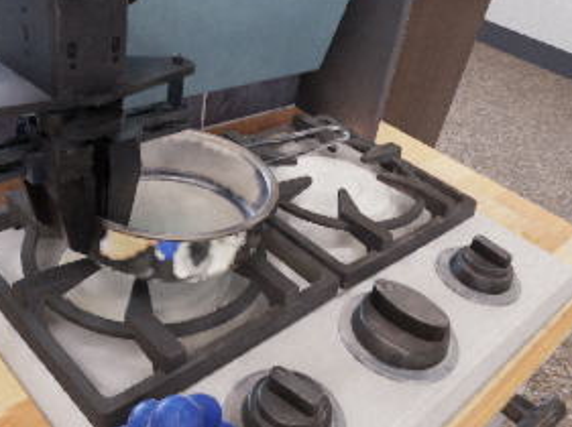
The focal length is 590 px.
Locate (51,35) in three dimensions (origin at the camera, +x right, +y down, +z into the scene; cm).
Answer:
(-7.0, -5.3, 17.8)

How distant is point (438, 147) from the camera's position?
1.792 meters

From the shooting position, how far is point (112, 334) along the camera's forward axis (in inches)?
9.12

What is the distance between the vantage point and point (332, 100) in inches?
18.82

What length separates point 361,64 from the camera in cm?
44.9

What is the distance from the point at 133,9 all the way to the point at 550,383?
1013mm

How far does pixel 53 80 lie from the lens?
186 millimetres

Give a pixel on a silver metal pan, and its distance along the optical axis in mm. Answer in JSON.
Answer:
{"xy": [176, 216], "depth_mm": 284}

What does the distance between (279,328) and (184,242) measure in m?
0.066

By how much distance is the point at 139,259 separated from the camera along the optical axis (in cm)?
23.1

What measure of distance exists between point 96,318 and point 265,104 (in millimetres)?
283

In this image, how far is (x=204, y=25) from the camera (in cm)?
34.3

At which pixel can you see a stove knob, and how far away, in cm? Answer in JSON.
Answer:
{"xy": [402, 314], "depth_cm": 26.2}

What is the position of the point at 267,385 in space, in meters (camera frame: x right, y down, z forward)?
(-0.007, 0.066, 0.220)

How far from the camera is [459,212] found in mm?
367

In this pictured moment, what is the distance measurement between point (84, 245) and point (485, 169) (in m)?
1.643
